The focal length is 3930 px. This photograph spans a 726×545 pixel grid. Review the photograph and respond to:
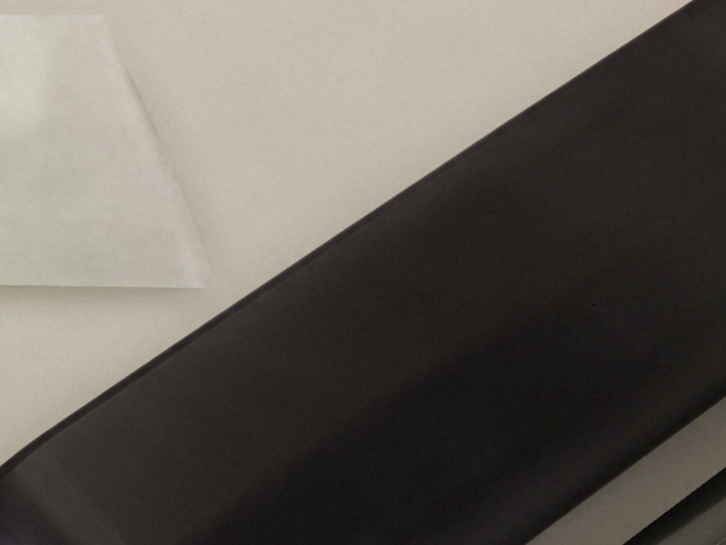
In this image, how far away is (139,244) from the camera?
422mm

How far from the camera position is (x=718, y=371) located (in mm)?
375

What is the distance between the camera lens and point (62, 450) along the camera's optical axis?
0.366 metres

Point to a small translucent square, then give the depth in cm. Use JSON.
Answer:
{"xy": [40, 154], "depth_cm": 42.5}

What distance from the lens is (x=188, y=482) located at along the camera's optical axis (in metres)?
0.365

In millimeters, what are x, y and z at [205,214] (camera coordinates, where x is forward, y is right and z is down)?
(430, -17, -6)

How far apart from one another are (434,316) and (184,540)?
33 mm

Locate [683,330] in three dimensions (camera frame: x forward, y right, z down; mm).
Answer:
(376, 31, 6)

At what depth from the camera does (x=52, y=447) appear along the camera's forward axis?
0.366 metres

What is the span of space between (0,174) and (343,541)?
0.078 metres

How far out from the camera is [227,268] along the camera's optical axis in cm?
42.7

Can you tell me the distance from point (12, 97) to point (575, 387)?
0.087 m

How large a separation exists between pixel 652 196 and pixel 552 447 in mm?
28

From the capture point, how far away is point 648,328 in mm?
375

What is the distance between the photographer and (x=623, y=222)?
37.9 centimetres
